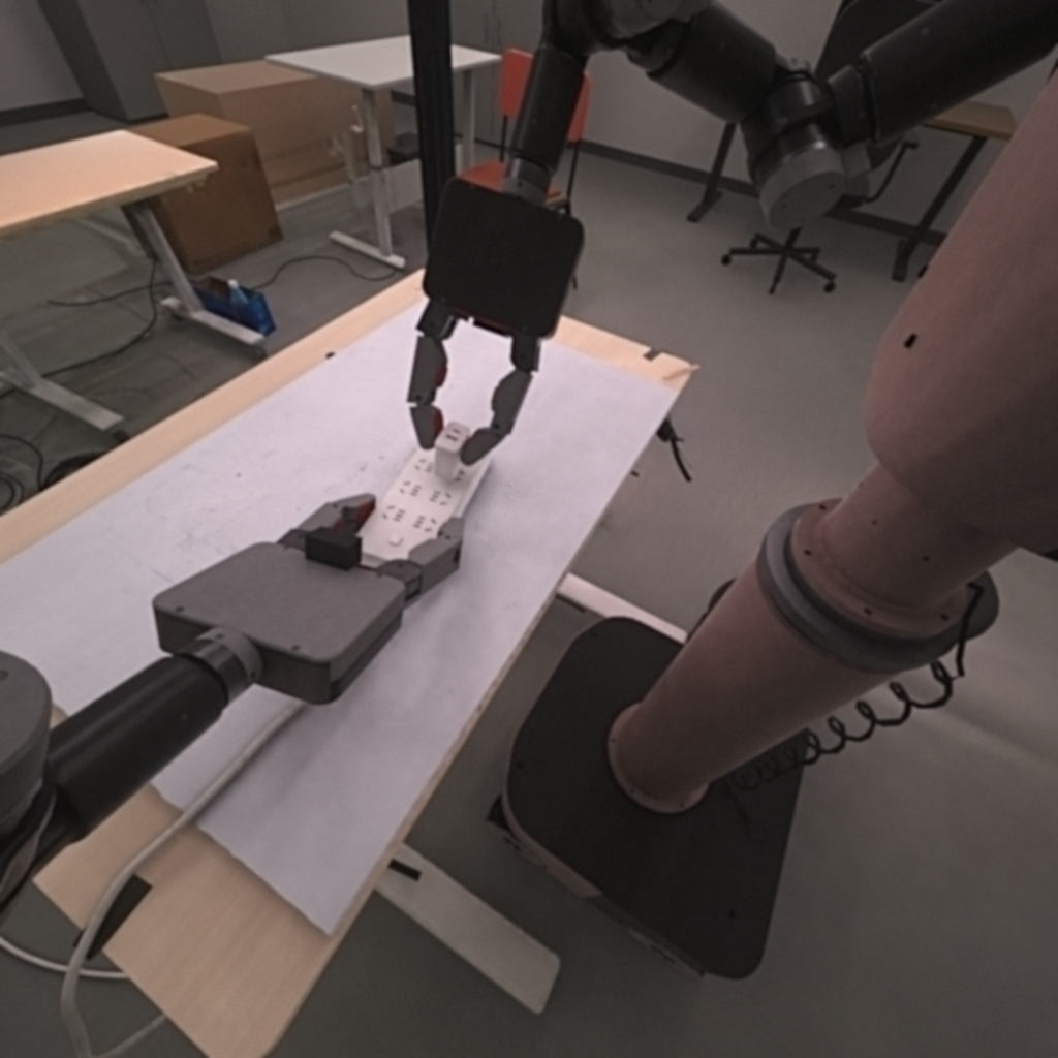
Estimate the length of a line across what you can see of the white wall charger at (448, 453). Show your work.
Actual span ≈ 6.8 cm
Endpoints: (442, 478), (457, 421)
Span in the image = √((457 − 442)² + (478 − 421)²) = 59 px
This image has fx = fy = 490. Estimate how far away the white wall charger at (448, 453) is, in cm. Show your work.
Depth = focal length × actual span / span in the image = 490 × 6.8 / 59 = 56.5 cm
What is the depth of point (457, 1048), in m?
0.840
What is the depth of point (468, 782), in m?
1.093
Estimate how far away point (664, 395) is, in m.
0.794
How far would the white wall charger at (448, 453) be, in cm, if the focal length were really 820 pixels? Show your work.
Depth = focal length × actual span / span in the image = 820 × 6.8 / 59 = 94.5 cm
